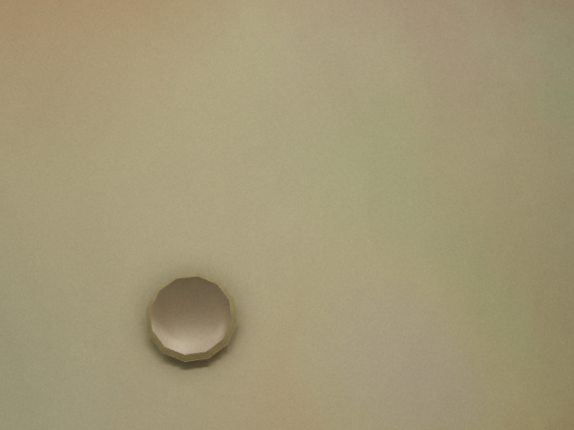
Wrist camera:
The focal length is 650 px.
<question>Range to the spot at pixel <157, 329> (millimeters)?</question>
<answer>It's about 118 millimeters away.</answer>
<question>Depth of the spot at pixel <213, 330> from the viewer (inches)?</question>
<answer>4.7 inches.</answer>
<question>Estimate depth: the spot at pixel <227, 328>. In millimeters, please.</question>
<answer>It's 119 millimeters away.</answer>
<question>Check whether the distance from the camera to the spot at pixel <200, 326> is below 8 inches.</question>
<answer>yes</answer>
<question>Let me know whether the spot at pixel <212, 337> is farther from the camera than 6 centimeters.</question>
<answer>yes</answer>
